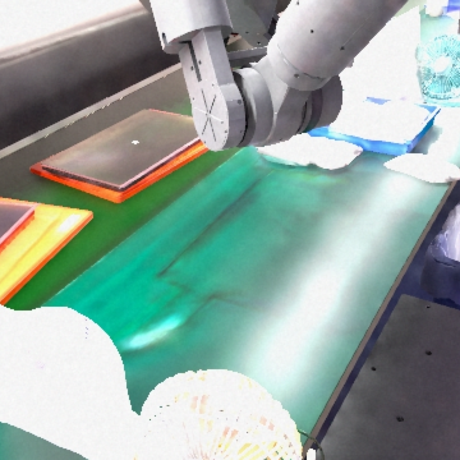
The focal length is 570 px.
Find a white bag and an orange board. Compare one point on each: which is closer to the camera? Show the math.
White bag: at (78, 387), depth ≈ 46.4 cm
Orange board: at (17, 252), depth ≈ 92.1 cm
Compare the depths: 46.4 < 92.1
Closer: white bag
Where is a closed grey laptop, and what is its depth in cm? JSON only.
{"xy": [152, 133], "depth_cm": 124.9}
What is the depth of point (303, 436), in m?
0.59
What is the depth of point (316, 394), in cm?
63.1
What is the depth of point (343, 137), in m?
1.16
